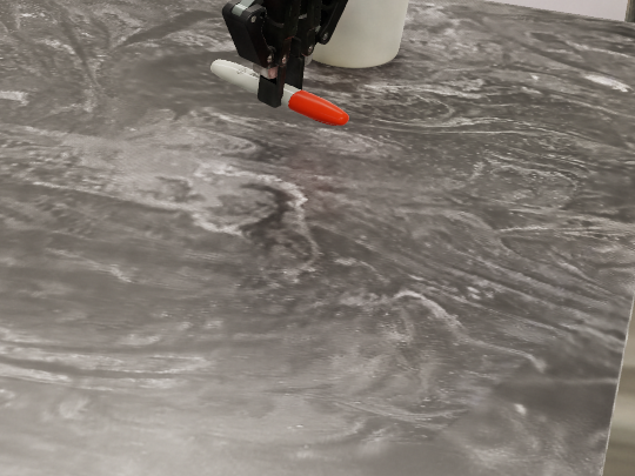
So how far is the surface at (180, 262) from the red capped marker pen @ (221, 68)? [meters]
0.27
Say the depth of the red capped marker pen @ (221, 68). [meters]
2.72
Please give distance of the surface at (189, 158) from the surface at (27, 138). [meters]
0.13
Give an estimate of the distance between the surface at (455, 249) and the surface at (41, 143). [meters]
0.34
